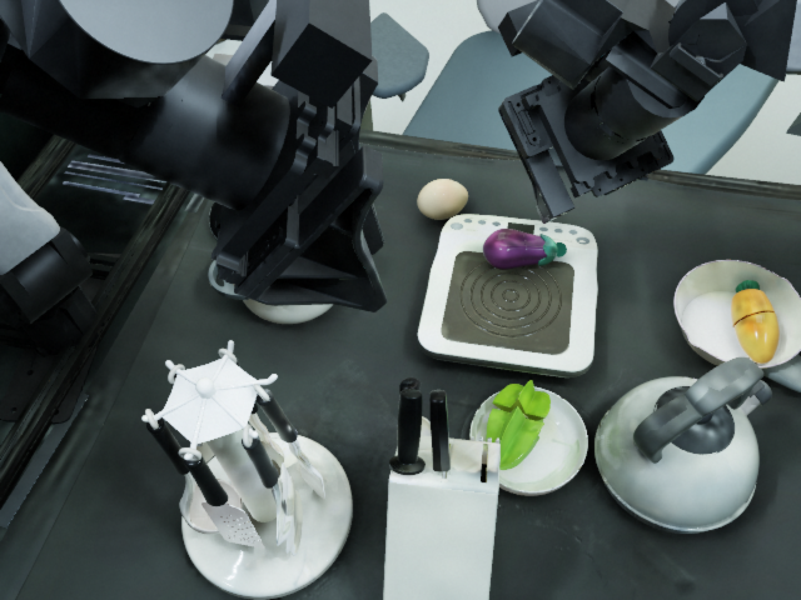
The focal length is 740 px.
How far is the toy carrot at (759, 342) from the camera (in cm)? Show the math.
Physical size ≈ 4.4 cm
Opposite edges: (753, 315), (765, 363)
Apparent size = sqrt((765 - 753)^2 + (363 - 315)^2) = 49 px
Depth = focal length * physical size / apparent size = 740 * 4.4 / 49 = 66.4 cm
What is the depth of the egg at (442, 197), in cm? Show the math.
Physical size ≈ 4.9 cm
Opposite edges: (425, 215), (458, 182)
Apparent size = sqrt((458 - 425)^2 + (215 - 182)^2) = 47 px
Depth = focal length * physical size / apparent size = 740 * 4.9 / 47 = 77.1 cm
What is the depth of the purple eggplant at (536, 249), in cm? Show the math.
Physical size ≈ 8.1 cm
Opposite edges: (483, 249), (566, 249)
Apparent size = 566 - 483 = 83 px
Depth = focal length * physical size / apparent size = 740 * 8.1 / 83 = 72.2 cm
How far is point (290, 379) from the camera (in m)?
0.686
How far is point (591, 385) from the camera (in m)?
0.669
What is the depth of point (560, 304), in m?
0.684
